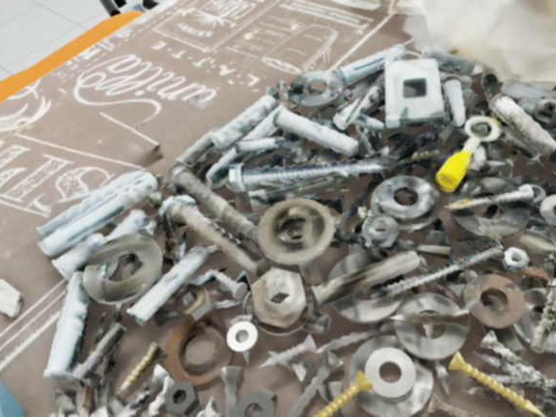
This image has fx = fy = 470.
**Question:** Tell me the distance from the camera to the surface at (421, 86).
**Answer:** 18.4 centimetres

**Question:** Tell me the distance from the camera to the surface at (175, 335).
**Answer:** 16.0 centimetres

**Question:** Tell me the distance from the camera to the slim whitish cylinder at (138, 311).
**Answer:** 15.6 centimetres

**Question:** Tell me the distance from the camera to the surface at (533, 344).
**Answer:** 12.7 centimetres

